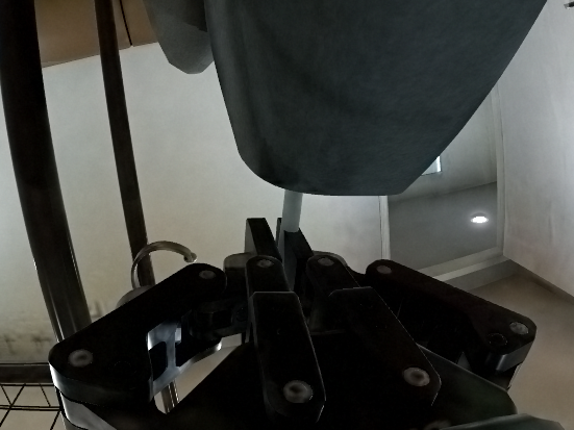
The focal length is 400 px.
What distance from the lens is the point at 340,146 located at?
0.267ft

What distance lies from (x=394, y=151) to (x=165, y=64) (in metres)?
1.995

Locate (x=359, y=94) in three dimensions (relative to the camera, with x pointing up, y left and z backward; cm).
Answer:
(1.9, -1.2, -6.4)

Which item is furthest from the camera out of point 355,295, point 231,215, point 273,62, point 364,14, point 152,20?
point 231,215

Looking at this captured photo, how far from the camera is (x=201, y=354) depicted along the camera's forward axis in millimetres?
116

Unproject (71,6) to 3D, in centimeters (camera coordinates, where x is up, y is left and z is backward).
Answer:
(94.0, 93.8, -145.4)

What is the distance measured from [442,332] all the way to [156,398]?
2.020 m

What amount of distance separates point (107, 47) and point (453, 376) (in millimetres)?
373

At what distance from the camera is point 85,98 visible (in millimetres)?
1791

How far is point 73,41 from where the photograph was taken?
61.66 inches

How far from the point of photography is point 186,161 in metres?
1.971

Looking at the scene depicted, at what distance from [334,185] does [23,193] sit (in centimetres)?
12.3

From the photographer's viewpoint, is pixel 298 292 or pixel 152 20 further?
pixel 152 20

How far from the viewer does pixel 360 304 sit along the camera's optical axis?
0.101 meters

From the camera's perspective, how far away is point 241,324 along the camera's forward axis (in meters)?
0.122

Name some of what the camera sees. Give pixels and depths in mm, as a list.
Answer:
- clothes rack [10,27]: 120 mm

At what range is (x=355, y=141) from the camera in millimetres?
78

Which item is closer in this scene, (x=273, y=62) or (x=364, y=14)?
(x=364, y=14)
